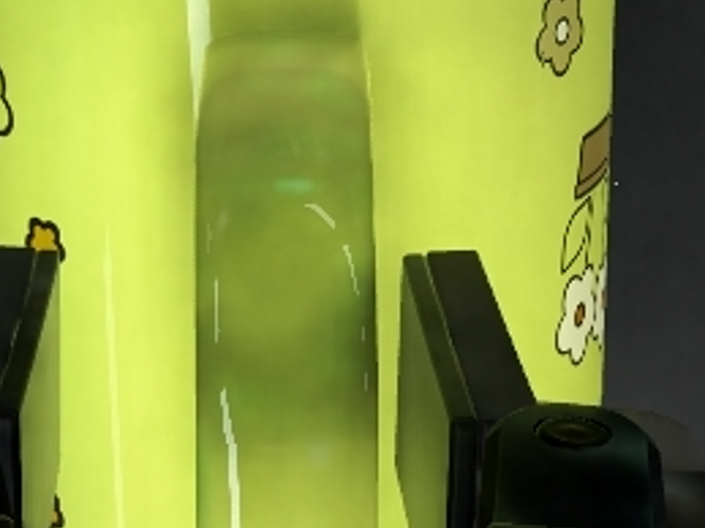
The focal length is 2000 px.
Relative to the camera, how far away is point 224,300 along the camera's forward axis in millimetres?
186

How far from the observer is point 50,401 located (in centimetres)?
17.0

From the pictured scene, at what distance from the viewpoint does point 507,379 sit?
0.155 meters

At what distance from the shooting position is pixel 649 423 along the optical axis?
157 millimetres

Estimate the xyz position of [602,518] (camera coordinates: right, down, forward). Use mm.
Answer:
(16, 16, 128)

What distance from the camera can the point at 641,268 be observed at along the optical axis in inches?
12.40

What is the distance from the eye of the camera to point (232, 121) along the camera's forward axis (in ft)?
0.632

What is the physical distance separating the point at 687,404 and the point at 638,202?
3.5 centimetres

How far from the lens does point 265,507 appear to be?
18.9 centimetres

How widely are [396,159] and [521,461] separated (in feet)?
0.279

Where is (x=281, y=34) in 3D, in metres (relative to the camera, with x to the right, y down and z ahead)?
(-0.007, -0.024, 0.208)

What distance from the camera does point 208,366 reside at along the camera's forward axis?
0.612ft

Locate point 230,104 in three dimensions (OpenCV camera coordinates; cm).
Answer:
(-1.2, -1.5, 19.4)

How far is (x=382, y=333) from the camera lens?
0.732 feet
